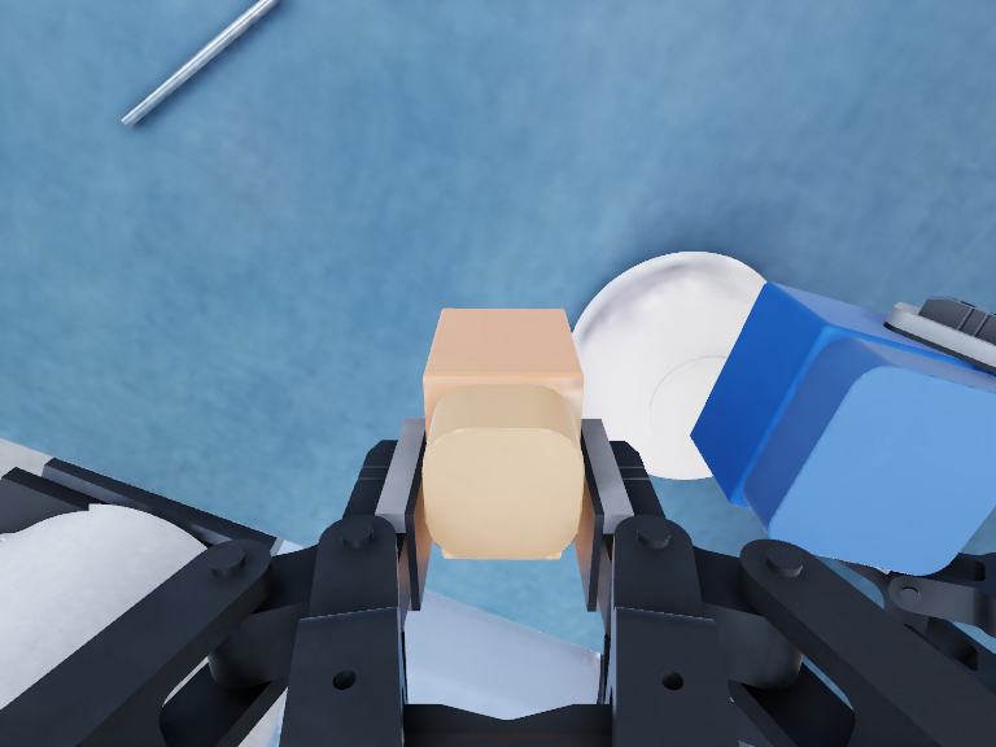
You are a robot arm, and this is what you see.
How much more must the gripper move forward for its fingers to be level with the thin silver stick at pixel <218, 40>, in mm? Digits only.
183
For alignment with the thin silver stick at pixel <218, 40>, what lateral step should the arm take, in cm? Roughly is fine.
left by 12
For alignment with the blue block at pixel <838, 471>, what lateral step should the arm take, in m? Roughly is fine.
right by 0.09
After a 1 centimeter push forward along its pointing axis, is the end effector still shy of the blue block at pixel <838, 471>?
Yes
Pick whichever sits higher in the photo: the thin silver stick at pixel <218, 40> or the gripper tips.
The thin silver stick at pixel <218, 40>
